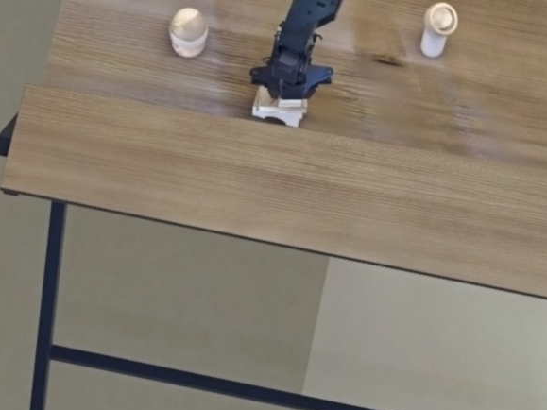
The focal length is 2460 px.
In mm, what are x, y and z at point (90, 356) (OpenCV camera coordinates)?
(-273, 226, 3658)

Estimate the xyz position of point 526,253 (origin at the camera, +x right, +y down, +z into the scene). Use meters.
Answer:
(0.305, 0.059, 2.962)

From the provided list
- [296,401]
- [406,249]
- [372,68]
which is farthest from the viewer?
[296,401]

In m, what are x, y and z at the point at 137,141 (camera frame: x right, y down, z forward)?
(-0.166, -0.078, 2.995)

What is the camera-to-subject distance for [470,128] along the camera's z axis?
315.3 cm

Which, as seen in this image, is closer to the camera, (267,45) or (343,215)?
(343,215)

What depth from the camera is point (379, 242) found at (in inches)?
116.58

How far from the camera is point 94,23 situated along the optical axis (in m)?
3.186

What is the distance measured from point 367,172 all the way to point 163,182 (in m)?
0.248

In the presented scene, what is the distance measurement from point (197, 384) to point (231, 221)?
731mm

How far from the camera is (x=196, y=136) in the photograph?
9.840 feet

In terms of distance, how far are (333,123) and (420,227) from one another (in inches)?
9.64

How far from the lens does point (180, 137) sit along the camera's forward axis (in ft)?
9.837

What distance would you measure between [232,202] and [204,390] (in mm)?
746

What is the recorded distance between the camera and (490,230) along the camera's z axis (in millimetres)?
2971

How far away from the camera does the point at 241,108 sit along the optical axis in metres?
3.153

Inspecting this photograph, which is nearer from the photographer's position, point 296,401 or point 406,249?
point 406,249

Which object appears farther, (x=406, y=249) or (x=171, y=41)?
(x=171, y=41)

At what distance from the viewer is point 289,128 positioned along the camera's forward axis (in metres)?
3.007

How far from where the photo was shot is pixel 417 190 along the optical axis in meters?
2.985

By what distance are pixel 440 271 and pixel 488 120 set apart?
29.0cm

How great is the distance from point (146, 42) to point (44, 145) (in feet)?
0.856

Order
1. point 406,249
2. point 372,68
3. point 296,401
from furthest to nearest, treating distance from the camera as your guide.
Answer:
point 296,401
point 372,68
point 406,249
